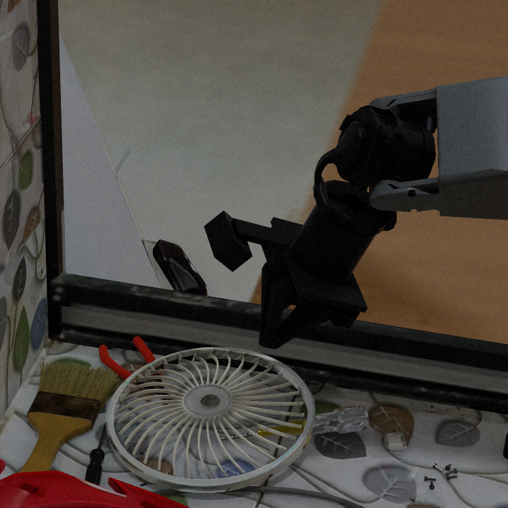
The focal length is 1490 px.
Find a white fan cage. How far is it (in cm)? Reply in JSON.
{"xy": [192, 405], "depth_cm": 136.6}
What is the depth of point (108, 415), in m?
1.37
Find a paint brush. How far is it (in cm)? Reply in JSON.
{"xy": [69, 386], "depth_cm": 140.6}
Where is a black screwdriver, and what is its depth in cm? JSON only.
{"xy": [96, 455], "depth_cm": 132.9}
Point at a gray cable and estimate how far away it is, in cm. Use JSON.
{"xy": [253, 488], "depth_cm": 131.9}
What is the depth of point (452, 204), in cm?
121.1
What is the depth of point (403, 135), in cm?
120.7
